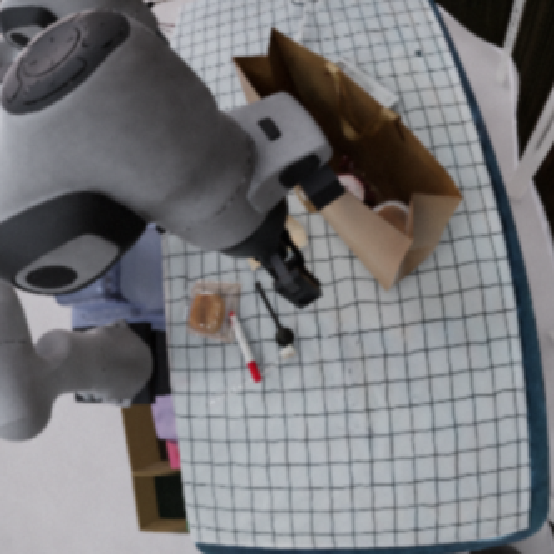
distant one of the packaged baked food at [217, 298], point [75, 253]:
The packaged baked food at [217, 298].
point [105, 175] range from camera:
0.192 metres.
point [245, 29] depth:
0.962 metres.
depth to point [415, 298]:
0.744 metres.
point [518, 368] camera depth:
0.671 metres.
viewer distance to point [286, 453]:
0.753 metres.
